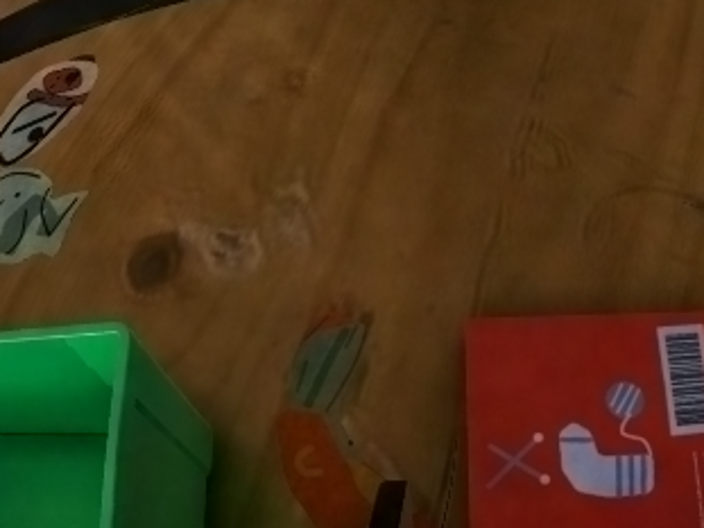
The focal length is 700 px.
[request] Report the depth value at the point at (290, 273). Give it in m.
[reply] 0.207 m
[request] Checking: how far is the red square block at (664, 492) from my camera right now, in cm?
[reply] 13.8 cm
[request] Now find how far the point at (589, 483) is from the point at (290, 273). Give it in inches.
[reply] 4.2 in
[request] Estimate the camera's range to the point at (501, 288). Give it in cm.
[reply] 19.2 cm
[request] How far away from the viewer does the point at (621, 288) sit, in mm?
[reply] 186 mm
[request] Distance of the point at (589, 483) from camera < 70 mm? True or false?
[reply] false
